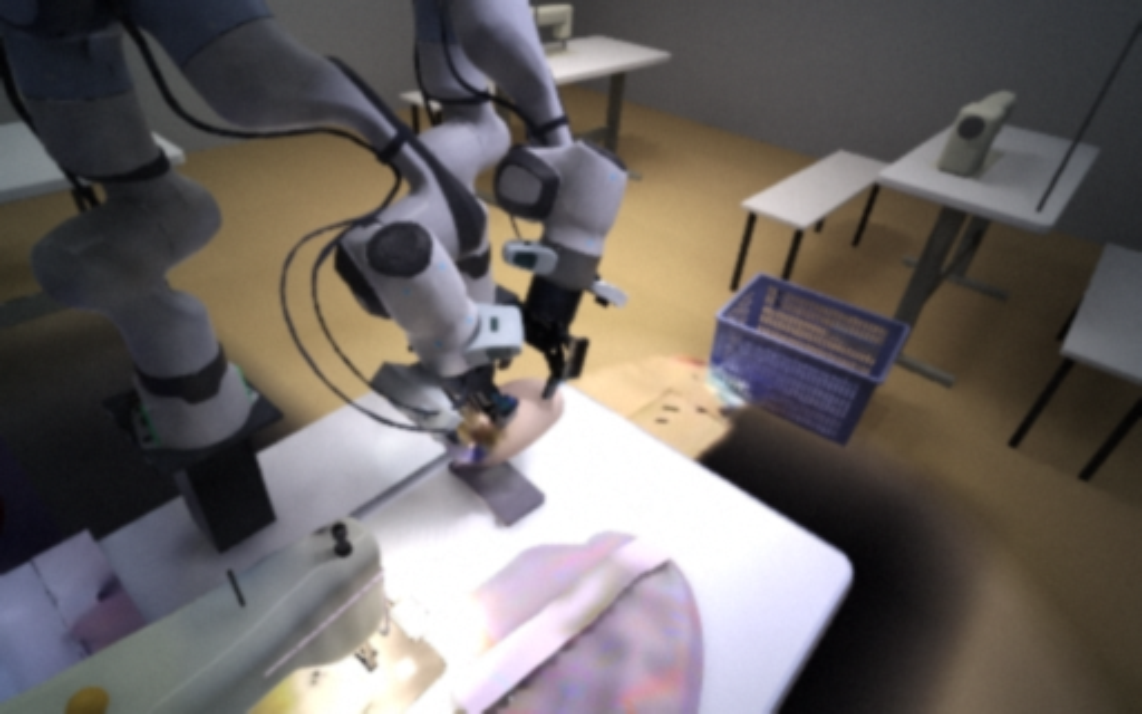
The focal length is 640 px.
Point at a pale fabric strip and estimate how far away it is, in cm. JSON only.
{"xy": [491, 686], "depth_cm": 71.9}
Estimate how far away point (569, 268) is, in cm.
83.7
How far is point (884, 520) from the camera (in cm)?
195.0
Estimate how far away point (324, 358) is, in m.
2.384
